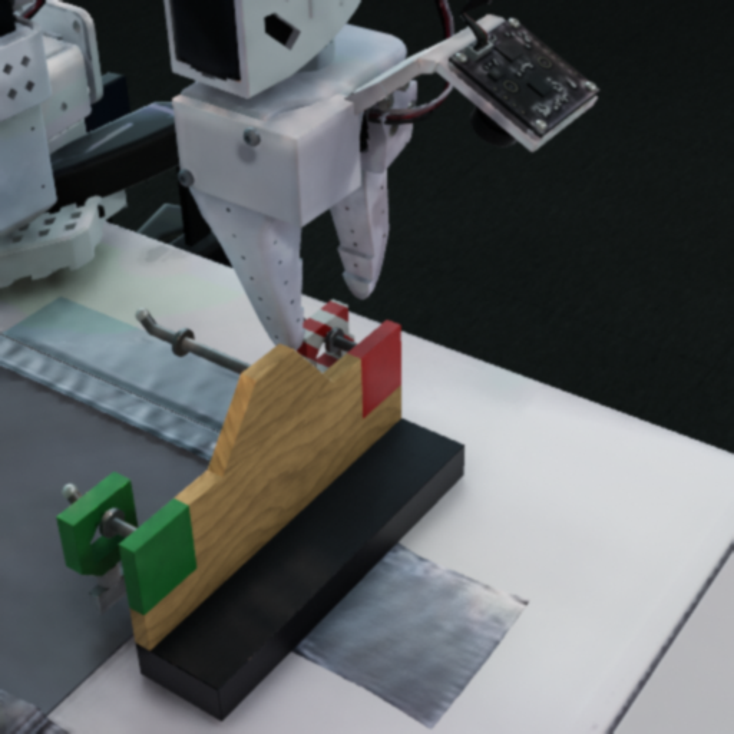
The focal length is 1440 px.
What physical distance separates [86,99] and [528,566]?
0.288 m

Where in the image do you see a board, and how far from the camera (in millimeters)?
(251, 529), 445 millimeters

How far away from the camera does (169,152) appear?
0.626 metres

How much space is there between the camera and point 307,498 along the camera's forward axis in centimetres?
46.7

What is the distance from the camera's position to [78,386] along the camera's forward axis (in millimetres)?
540

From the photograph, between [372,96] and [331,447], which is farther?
[331,447]

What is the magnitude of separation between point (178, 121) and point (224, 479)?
0.341ft

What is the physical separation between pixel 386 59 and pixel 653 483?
17.6cm

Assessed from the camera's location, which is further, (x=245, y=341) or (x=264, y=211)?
(x=245, y=341)

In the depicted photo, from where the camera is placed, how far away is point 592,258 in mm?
1944

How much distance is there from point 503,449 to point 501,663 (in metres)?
0.099

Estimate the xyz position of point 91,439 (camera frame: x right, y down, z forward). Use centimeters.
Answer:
(-9.9, 2.6, 51.8)

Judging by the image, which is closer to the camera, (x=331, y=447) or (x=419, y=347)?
(x=331, y=447)

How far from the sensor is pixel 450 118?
227.6 centimetres

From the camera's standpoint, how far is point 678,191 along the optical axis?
6.828ft

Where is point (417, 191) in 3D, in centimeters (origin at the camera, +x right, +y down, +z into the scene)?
(7.4, -25.5, 209.6)

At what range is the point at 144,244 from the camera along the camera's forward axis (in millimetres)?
625

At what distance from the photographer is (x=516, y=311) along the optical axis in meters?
1.849
